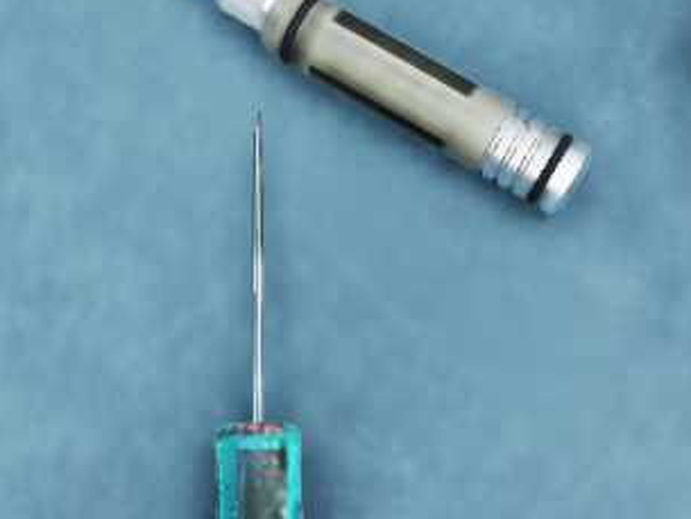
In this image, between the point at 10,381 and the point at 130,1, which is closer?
the point at 10,381

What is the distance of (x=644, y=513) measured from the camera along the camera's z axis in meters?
0.23

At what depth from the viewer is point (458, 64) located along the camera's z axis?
260 mm

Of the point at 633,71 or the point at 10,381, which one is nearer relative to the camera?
the point at 10,381

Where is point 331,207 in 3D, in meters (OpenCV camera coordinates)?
(-0.003, -0.012, 0.249)

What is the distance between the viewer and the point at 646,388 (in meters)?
0.24

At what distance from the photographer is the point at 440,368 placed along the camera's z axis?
0.24 metres

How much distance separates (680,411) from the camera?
0.781 ft

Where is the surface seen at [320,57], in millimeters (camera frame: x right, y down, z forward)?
(-6, -45, 244)

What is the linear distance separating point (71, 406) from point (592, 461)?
0.12 metres

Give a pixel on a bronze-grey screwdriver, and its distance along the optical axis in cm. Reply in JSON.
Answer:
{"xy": [338, 46], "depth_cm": 24.2}

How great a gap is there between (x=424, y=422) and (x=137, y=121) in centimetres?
9.8

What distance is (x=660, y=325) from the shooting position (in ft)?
0.80

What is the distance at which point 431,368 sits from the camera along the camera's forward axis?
0.24 metres

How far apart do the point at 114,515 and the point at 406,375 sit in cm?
7.1

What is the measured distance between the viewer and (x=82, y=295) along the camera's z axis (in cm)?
24.1

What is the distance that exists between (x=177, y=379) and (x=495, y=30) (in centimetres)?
11.3
